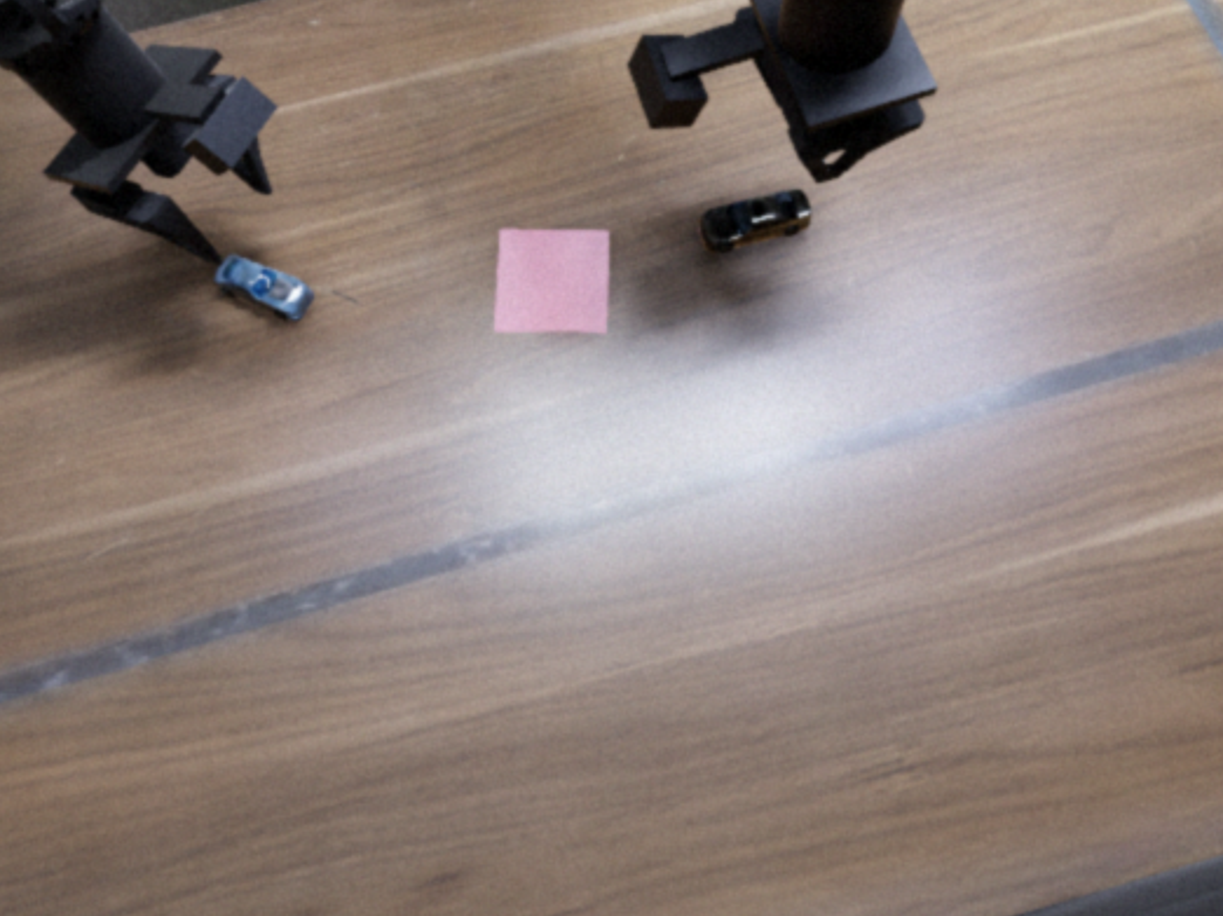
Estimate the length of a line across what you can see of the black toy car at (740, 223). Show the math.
Actual size ≈ 7.5 cm
Edges: (700, 234), (810, 207)
Size in the image = √((810 − 700)² + (234 − 207)²) = 113 px
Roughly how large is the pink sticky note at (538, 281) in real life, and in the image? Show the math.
Actual size ≈ 7.6 cm
Edges: (496, 281), (608, 281)
Size in the image = 608 − 496 = 112 px
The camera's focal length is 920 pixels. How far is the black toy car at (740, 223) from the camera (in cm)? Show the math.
Distance from the camera = focal length × actual size / size in the image = 920 × 7.5 / 113 = 61.1 cm
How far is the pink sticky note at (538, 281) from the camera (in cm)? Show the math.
Distance from the camera = focal length × actual size / size in the image = 920 × 7.6 / 112 = 62.4 cm
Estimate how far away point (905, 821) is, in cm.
50.5
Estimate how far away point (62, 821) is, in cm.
53.3
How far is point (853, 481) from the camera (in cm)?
57.1
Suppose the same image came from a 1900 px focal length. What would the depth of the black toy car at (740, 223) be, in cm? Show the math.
Distance from the camera = focal length × actual size / size in the image = 1900 × 7.5 / 113 = 126.1 cm
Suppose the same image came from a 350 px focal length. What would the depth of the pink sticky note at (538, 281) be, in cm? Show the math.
Distance from the camera = focal length × actual size / size in the image = 350 × 7.6 / 112 = 23.8 cm
